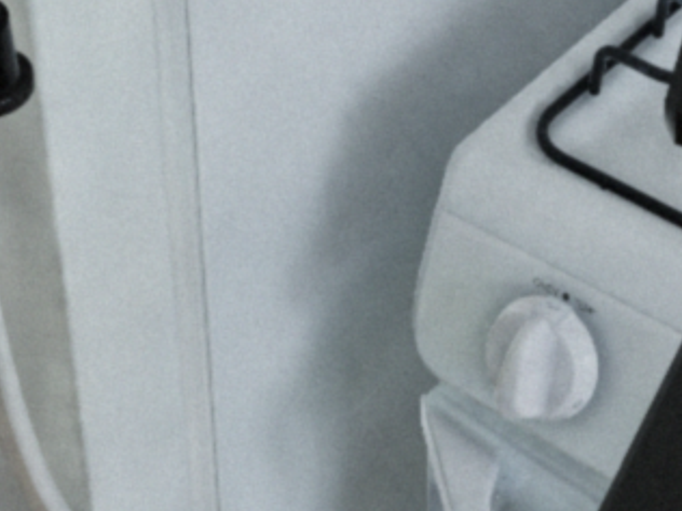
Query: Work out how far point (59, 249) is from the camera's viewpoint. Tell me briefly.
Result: 42.4 inches or so.
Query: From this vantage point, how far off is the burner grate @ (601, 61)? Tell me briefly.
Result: Looks like 45.5 inches.
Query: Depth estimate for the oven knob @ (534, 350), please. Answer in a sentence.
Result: The oven knob @ (534, 350) sits about 43.1 inches away.
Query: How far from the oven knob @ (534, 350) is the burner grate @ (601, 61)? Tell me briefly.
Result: Estimated: 6.2 inches.
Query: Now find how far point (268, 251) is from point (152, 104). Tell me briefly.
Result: Around 6.7 inches.
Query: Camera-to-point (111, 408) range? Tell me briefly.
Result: Approximately 46.2 inches.
